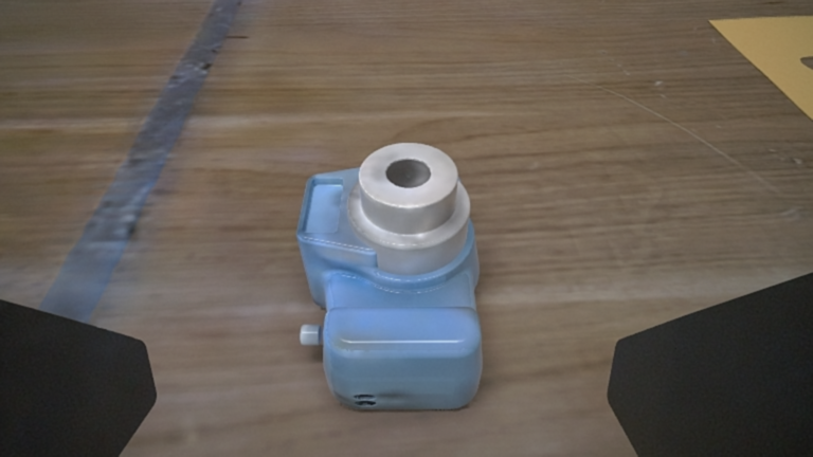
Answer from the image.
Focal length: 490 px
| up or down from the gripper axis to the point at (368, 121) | up |
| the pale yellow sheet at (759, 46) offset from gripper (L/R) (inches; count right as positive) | +8.2 |
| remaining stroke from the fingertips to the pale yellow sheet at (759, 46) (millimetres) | 238 |
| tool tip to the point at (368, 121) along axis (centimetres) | 17.3 |
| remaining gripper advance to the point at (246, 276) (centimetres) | 8.9 |
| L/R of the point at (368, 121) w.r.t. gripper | left |
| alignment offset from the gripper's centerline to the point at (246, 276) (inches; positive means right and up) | (-2.1, -1.1) |
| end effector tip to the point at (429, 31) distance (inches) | 10.4 |
